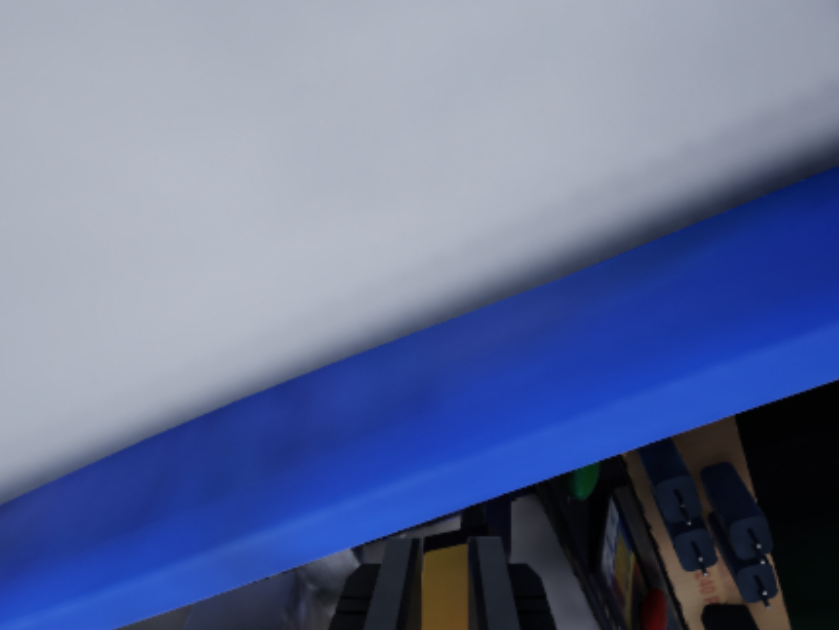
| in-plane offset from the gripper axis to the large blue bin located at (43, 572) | 15.9 centimetres to the left; 5.8 centimetres down |
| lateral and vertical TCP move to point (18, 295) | 18.7 centimetres to the left; 4.9 centimetres up |
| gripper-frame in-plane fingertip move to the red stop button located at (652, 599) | 14.2 centimetres to the right; 17.9 centimetres down |
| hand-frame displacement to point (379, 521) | 2.1 centimetres to the left; 1.6 centimetres down; 6.2 centimetres forward |
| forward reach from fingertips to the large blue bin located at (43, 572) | 10.6 centimetres |
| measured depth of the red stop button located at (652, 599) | 38.9 centimetres |
